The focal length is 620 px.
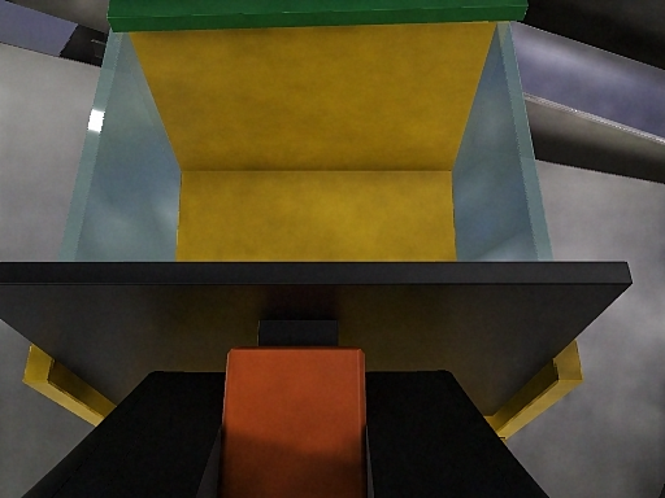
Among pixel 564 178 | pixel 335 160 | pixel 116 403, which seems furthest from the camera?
pixel 564 178

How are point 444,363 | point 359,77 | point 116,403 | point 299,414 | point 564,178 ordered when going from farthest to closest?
point 564,178 > point 359,77 > point 116,403 > point 444,363 > point 299,414

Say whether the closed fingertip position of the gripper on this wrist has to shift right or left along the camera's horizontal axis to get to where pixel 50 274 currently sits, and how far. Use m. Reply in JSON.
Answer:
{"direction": "left", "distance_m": 0.027}

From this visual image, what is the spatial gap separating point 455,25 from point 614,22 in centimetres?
14.1

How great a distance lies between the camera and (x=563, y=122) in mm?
217

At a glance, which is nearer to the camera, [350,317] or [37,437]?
[350,317]

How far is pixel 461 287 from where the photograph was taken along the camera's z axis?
69 millimetres

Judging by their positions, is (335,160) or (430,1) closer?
(430,1)

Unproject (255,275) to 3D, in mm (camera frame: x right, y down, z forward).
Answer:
(-9, 3, 69)

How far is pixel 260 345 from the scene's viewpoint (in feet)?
0.250

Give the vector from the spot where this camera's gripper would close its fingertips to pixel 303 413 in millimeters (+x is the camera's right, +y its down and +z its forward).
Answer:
(1, -7, -17)

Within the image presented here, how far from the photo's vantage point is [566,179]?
22.0cm

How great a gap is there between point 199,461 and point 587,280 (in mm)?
45

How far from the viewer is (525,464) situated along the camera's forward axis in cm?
17.5

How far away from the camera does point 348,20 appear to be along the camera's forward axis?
0.397ft

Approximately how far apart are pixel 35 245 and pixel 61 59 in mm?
84

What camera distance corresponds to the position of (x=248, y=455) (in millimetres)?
66

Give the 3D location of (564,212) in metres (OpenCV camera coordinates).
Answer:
(0.080, -0.013, 0.213)

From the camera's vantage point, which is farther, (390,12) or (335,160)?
(335,160)

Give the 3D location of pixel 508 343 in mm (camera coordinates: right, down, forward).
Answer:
(24, 13, 86)

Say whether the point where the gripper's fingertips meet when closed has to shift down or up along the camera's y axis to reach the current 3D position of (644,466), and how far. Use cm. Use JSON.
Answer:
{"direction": "down", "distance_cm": 3.6}

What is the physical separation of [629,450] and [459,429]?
0.448 feet

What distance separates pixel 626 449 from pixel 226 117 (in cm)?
14.4

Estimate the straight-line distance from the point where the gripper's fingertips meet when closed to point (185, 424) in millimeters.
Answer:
22

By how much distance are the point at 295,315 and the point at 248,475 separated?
20mm

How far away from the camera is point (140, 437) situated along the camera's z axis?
0.214 ft

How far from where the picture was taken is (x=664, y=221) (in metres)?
0.212
